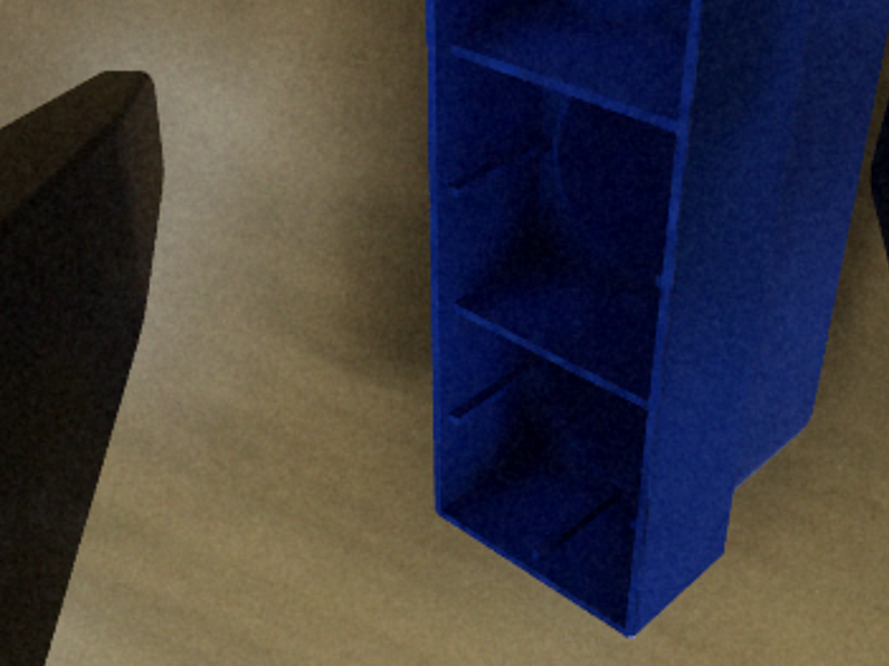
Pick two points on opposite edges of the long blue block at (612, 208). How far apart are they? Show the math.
Physical size ≈ 4.8 cm
Endpoints: (430, 208), (853, 208)
Size in the image = 853 - 430 = 423 px
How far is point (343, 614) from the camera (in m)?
0.219
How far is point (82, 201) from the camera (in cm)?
8.9
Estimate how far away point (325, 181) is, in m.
0.171
